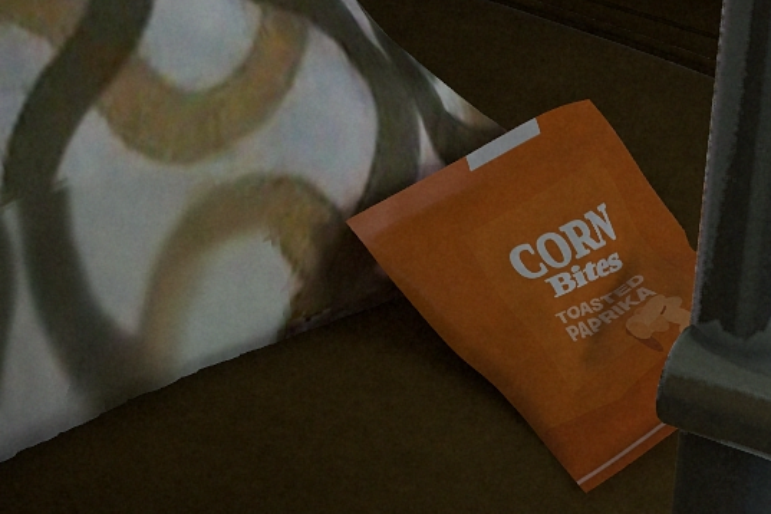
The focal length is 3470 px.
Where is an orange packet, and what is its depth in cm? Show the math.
Pixel: (557, 191)
Edges: (465, 156), (670, 434)
Size in the image = sqrt((670 - 465)**2 + (434 - 156)**2) = 345 px
True size ~ 12.7 cm
Distance from the camera = focal length * true size / size in the image = 3470 * 12.7 / 345 = 127.7 cm
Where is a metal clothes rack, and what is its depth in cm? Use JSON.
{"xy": [767, 292], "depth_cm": 65.6}
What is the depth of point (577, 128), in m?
1.30
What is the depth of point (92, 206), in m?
1.17
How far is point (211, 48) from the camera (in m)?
1.20
